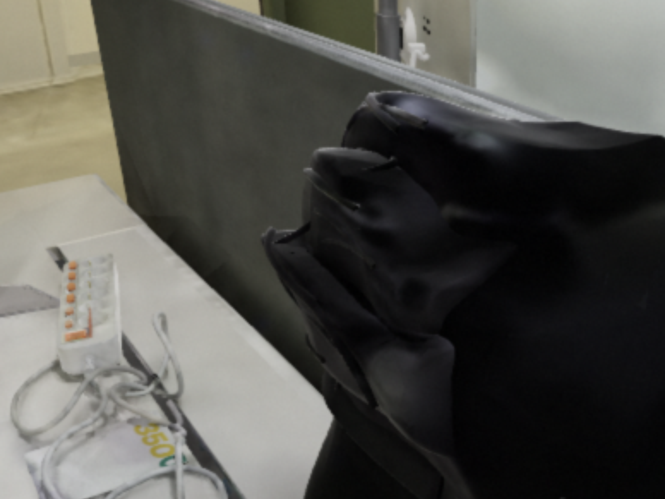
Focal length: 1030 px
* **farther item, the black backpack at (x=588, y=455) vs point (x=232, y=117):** point (x=232, y=117)
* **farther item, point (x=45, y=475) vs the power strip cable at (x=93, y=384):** power strip cable at (x=93, y=384)
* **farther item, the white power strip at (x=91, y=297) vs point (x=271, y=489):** white power strip at (x=91, y=297)
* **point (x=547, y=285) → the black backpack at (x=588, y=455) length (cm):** 9
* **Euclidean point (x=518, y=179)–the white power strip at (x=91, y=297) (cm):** 95
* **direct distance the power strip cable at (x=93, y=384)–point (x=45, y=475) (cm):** 18
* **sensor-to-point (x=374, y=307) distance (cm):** 61
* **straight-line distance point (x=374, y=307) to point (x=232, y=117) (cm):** 82
